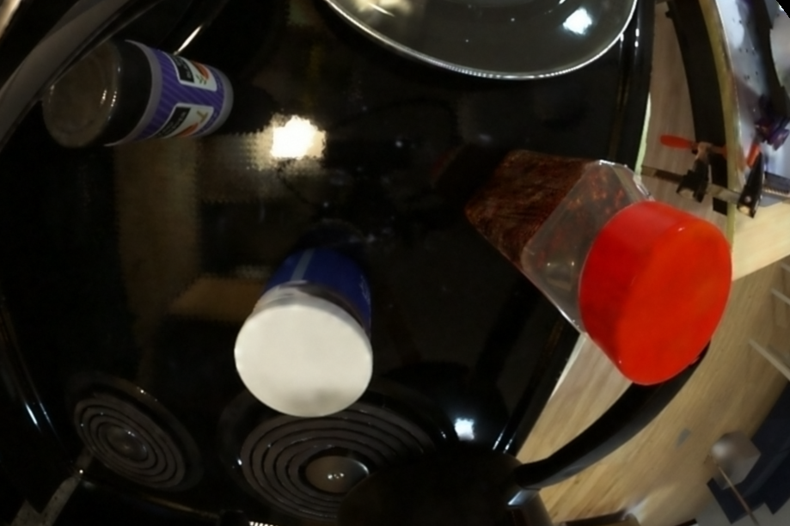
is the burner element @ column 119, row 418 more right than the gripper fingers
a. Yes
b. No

b

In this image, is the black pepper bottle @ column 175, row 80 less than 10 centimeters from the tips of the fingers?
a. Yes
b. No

b

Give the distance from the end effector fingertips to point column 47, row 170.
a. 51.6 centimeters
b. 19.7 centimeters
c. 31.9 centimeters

c

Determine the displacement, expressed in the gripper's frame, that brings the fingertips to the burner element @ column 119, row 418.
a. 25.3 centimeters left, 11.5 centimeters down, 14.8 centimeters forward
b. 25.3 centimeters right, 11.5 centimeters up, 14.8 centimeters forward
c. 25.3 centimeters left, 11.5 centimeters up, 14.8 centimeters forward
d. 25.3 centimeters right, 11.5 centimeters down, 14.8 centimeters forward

a

